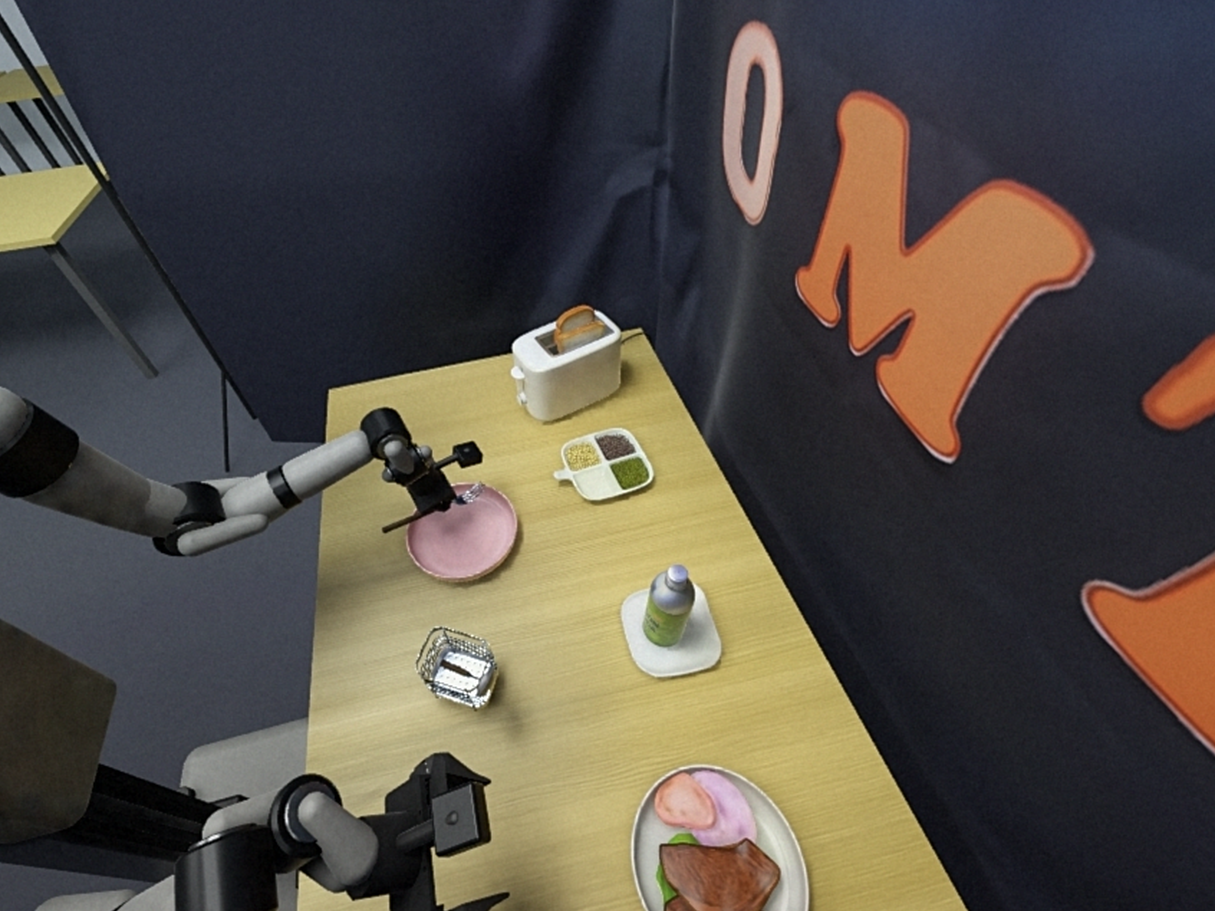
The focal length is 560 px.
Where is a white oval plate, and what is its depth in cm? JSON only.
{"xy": [654, 832], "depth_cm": 71.9}
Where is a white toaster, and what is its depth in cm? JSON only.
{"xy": [534, 367], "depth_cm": 111.1}
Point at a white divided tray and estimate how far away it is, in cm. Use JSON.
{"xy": [605, 486], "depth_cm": 109.3}
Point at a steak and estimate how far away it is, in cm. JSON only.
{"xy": [741, 865], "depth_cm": 67.7}
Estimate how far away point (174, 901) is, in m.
0.390
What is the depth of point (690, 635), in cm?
88.4
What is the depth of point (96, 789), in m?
0.830
